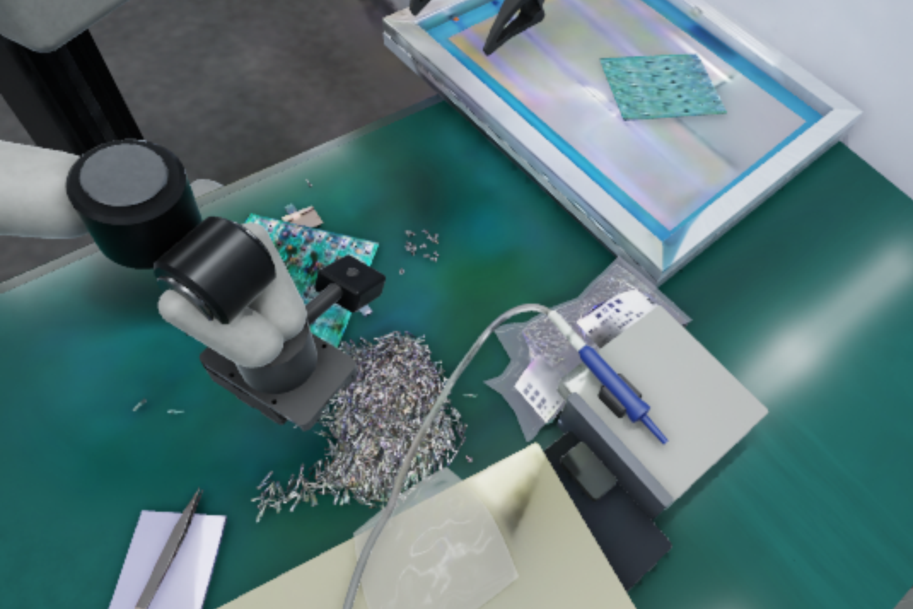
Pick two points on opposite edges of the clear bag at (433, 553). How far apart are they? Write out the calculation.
True size ≈ 11.4 cm
Edge pixels: (363, 592), (494, 520)
Apparent size = √((494 − 363)² + (592 − 520)²) = 149 px
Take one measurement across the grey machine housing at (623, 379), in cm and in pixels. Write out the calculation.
True size ≈ 20.3 cm
Edge pixels: (554, 310), (711, 467)
Apparent size = √((711 − 554)² + (467 − 310)²) = 222 px
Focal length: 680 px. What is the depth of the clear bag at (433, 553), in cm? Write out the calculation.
Depth = focal length × true size ÷ apparent size = 680 × 11.4 ÷ 149 = 52.0 cm
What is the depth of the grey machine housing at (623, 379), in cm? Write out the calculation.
Depth = focal length × true size ÷ apparent size = 680 × 20.3 ÷ 222 = 62.2 cm
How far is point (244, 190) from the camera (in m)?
0.782
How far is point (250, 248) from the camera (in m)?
0.438
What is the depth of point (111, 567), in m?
0.568
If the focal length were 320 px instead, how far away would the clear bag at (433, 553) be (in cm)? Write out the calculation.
Depth = focal length × true size ÷ apparent size = 320 × 11.4 ÷ 149 = 24.5 cm
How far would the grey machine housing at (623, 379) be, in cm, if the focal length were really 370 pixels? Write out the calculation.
Depth = focal length × true size ÷ apparent size = 370 × 20.3 ÷ 222 = 33.8 cm
